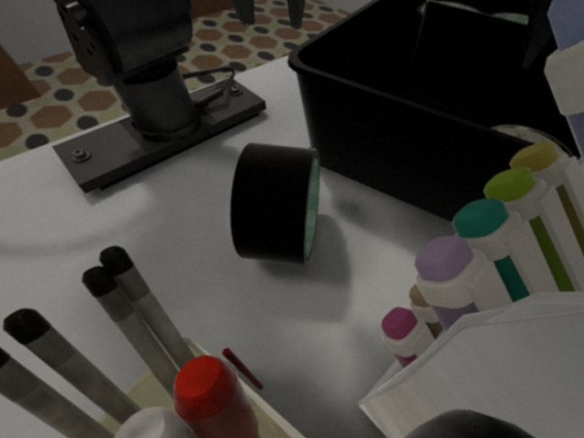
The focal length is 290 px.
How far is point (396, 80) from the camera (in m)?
0.383
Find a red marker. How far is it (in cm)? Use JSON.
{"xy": [207, 409], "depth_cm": 7.8}
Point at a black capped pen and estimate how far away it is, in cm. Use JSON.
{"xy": [106, 285], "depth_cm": 10.1}
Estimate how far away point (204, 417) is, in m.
0.078
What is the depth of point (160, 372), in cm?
12.3
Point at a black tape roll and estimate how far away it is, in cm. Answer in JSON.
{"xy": [261, 175], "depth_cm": 18.4}
